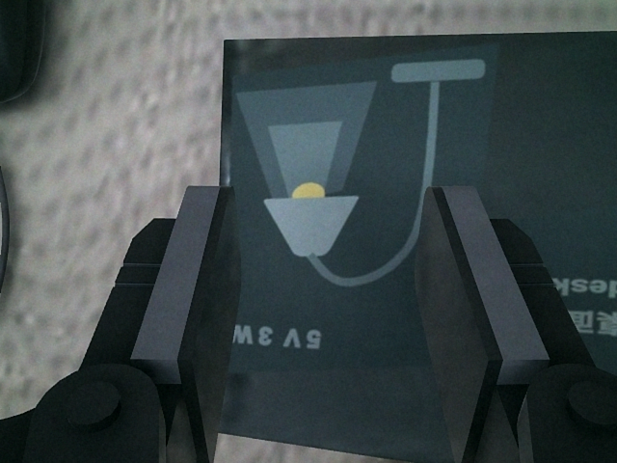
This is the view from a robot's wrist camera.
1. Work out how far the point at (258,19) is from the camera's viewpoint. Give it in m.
0.229 metres.
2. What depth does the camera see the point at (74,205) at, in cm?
Close to 23.9 centimetres.
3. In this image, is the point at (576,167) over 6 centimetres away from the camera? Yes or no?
yes
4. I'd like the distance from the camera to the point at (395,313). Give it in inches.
I'd say 5.7 inches.
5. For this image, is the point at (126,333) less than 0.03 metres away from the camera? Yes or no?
no
